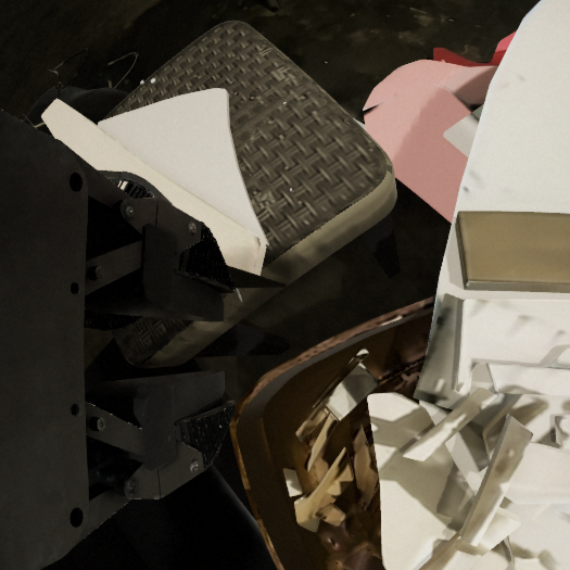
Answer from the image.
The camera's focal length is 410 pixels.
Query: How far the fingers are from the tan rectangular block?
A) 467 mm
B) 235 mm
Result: B
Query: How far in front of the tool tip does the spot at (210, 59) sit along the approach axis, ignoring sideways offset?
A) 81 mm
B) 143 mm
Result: B
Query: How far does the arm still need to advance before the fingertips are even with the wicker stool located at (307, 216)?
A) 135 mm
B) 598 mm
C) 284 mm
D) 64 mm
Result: A
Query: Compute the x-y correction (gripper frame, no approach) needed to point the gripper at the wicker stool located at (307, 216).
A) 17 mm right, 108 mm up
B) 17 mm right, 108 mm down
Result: A
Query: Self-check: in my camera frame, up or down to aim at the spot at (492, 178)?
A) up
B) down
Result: A
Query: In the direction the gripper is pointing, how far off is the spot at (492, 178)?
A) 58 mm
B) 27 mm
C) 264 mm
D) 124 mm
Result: D
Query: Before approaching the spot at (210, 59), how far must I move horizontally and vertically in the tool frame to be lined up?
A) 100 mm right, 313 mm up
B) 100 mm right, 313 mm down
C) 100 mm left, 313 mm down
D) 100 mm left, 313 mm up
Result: D
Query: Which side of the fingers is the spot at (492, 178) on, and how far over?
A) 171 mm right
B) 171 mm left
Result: A
